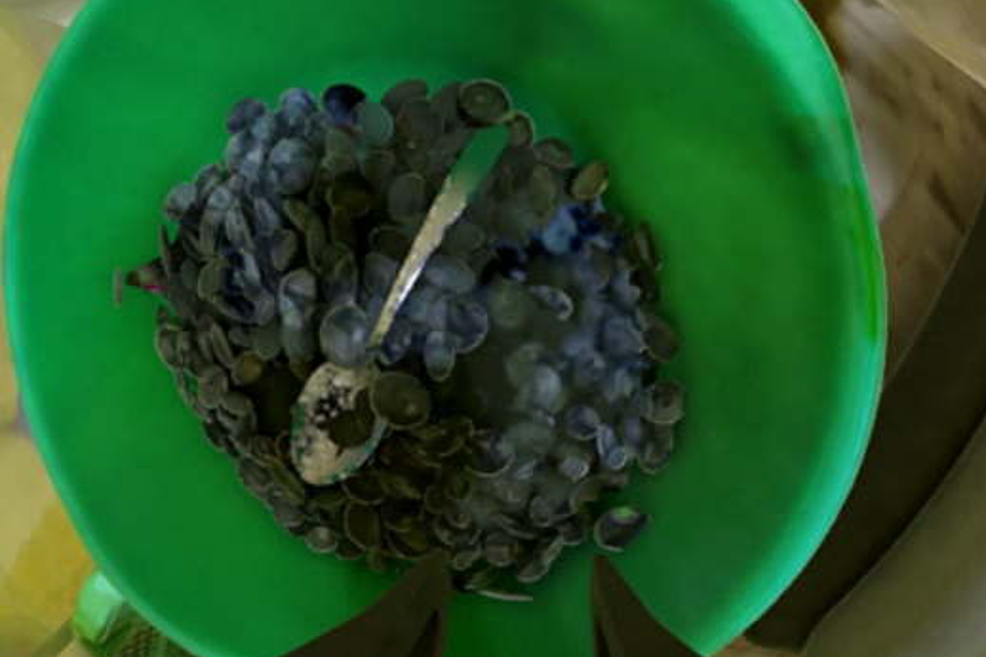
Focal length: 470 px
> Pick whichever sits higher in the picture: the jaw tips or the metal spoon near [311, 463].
The metal spoon near [311, 463]
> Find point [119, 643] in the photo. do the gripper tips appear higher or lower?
Higher
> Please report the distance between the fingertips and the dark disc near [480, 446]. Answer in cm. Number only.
9.9
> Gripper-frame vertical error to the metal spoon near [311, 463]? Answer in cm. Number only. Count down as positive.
2.4
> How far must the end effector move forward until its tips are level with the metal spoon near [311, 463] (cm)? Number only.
6.9
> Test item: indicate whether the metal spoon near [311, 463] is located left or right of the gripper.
left
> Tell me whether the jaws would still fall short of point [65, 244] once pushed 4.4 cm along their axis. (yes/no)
Yes
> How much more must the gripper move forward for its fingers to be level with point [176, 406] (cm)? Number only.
10.3
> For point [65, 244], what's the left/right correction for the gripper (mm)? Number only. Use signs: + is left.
221
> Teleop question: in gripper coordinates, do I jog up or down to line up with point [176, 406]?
down
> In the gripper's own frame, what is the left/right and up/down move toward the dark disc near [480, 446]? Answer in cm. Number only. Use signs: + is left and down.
2.2, 2.4
